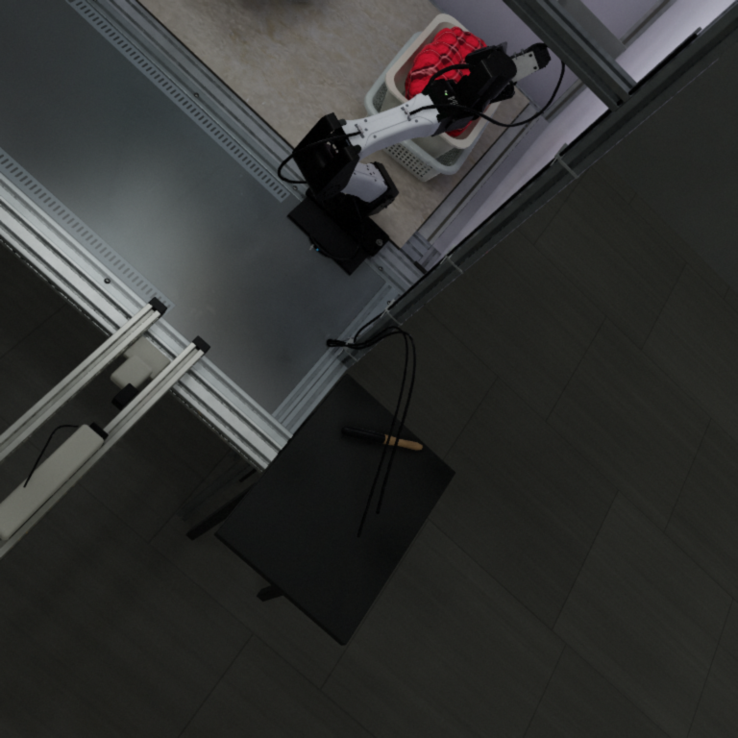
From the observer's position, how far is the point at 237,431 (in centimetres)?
142.7

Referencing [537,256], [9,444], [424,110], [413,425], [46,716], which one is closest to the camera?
[9,444]

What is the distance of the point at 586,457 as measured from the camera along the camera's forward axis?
2.79m

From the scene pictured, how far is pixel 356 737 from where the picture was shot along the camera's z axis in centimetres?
208.9

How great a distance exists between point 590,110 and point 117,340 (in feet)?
3.22

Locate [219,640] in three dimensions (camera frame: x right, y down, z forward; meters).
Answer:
(-0.384, 0.698, 2.021)

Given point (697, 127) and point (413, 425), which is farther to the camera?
point (697, 127)

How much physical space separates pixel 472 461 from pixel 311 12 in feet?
4.67

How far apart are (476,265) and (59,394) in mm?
1878

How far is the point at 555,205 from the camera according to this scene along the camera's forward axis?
10.475 feet

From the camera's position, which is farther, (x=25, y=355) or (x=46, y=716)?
(x=25, y=355)

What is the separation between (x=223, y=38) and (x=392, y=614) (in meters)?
1.57

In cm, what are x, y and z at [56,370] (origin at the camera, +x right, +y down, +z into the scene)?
(-82.6, 0.4, 207.8)

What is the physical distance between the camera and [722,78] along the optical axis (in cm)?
294.6

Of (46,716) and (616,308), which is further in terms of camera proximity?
(616,308)

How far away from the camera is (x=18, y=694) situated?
1.79m

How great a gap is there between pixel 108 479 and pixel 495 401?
130.2 centimetres

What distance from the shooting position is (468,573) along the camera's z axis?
241.4 centimetres

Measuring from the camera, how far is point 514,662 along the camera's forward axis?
2.38 metres

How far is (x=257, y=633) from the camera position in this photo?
6.787 feet

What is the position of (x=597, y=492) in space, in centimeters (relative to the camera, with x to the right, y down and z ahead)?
(80.0, 43.3, 275.5)

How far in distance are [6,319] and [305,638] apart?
45.70 inches

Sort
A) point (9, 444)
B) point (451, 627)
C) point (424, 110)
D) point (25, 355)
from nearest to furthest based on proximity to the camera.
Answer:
point (9, 444) → point (424, 110) → point (25, 355) → point (451, 627)
